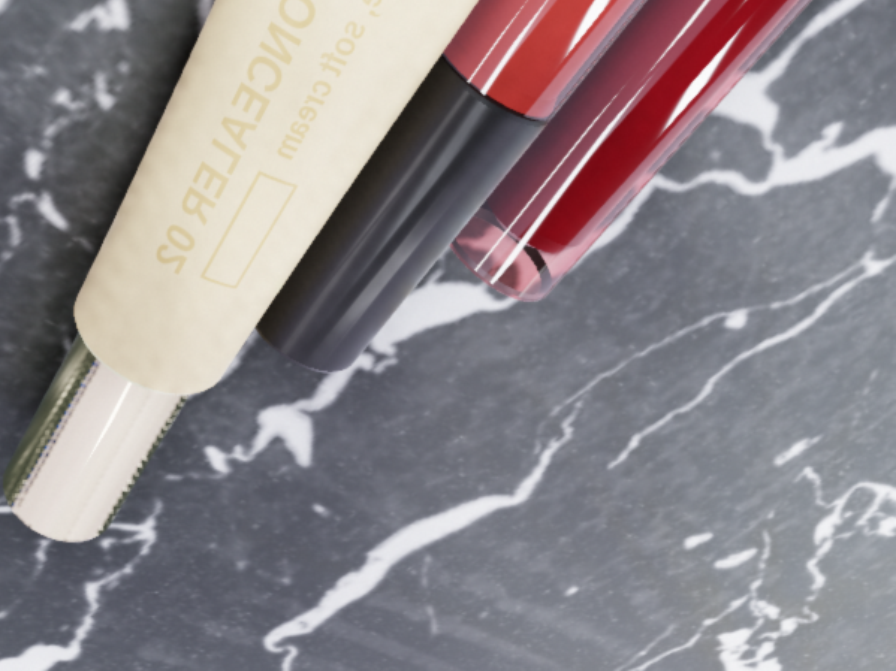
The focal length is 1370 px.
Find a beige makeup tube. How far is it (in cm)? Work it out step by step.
Location: (172, 299)
Endpoints: (181, 74), (348, 188)
Apparent span = sqrt((348 - 181)^2 + (188 - 74)^2) = 202 px
True span ≈ 2.0 cm
Depth = focal length * true span / apparent span = 1370 * 2.0 / 202 = 13.6 cm
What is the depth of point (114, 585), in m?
0.205
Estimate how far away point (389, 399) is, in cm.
18.9
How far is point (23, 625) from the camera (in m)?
0.208
